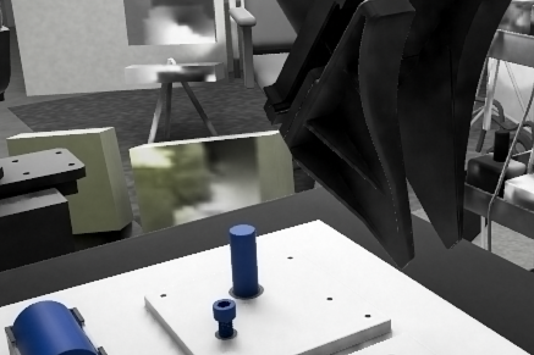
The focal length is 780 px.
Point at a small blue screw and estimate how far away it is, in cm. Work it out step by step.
Location: (226, 316)
Endpoints: (224, 298), (224, 337)
Apparent size = 337 - 298 = 39 px
Real size ≈ 2.2 cm
Distance from the camera = focal length × real size / apparent size = 780 × 2.2 / 39 = 44.0 cm
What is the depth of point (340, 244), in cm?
56.1
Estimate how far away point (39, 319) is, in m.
0.410
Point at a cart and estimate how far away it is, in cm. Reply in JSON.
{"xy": [511, 35], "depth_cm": 138.6}
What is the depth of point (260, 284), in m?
0.491
